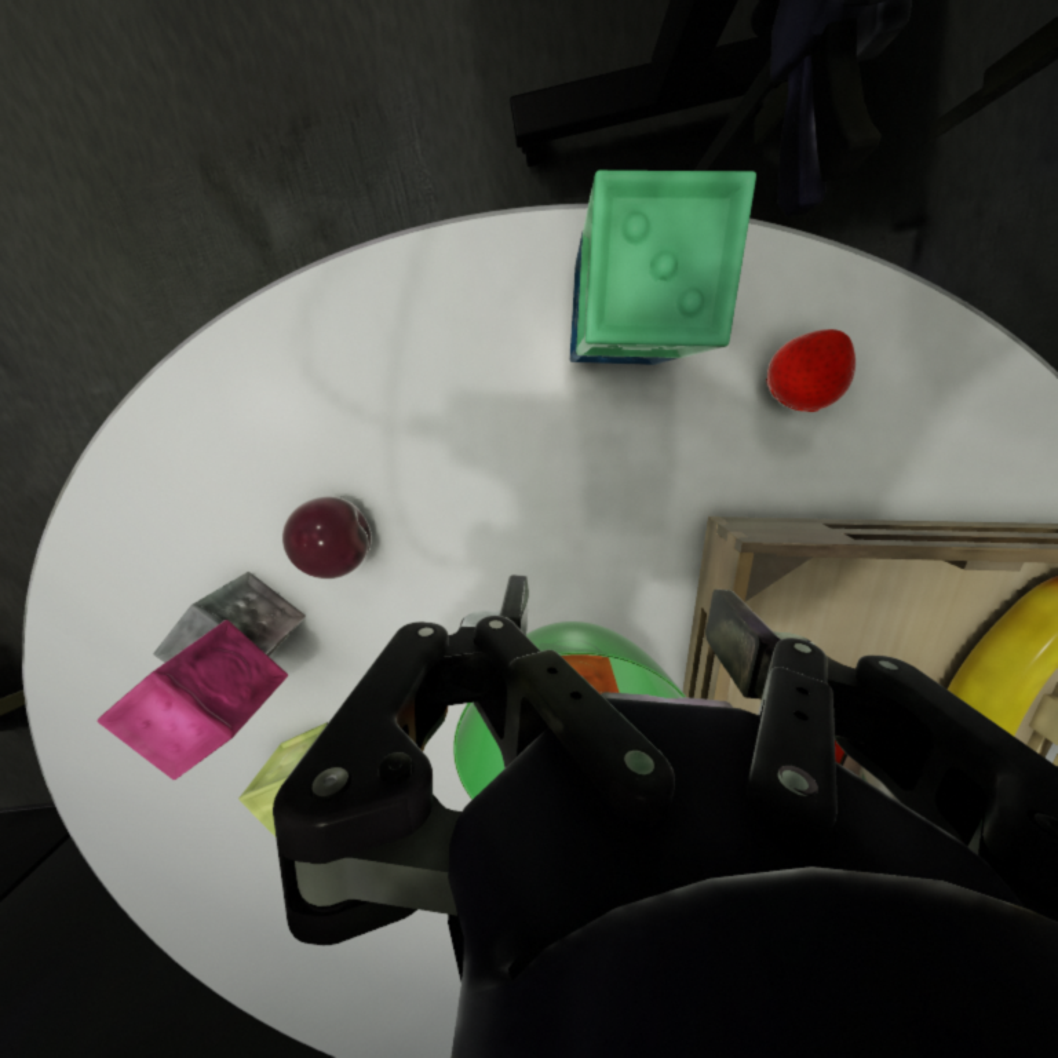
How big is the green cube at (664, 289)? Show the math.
Real size ≈ 7.2 cm
Opposite edges: (661, 356), (671, 171)
Size in the image = √((671 - 661)² + (356 - 171)²) = 185 px
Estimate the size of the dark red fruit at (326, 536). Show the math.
Real size ≈ 5.1 cm
Opposite edges: (296, 567), (356, 507)
Size in the image = √((356 - 296)² + (567 - 507)²) = 85 px
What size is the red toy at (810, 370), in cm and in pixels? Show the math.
Real size ≈ 4.1 cm
Opposite edges: (810, 332), (810, 411)
Size in the image = 411 - 332 = 79 px
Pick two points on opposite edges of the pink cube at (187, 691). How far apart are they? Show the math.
Real size ≈ 5.4 cm
Opposite edges: (163, 664), (229, 740)
Size in the image = √((229 - 163)² + (740 - 664)²) = 101 px
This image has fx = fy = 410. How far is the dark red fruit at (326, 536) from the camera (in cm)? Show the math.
Depth = focal length · real size / size in the image = 410 · 5.1 / 85 = 24.6 cm
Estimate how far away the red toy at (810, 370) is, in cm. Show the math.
Depth = focal length · real size / size in the image = 410 · 4.1 / 79 = 21.3 cm
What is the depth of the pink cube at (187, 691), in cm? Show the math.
Depth = focal length · real size / size in the image = 410 · 5.4 / 101 = 21.9 cm
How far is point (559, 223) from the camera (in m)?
0.234
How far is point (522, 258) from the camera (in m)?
0.240
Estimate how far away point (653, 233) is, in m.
0.145
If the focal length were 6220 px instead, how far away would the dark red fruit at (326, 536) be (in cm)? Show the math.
Depth = focal length · real size / size in the image = 6220 · 5.1 / 85 = 373.2 cm
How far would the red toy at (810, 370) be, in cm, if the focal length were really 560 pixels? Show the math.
Depth = focal length · real size / size in the image = 560 · 4.1 / 79 = 29.1 cm
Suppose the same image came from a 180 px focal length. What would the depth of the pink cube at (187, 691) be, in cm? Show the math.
Depth = focal length · real size / size in the image = 180 · 5.4 / 101 = 9.6 cm
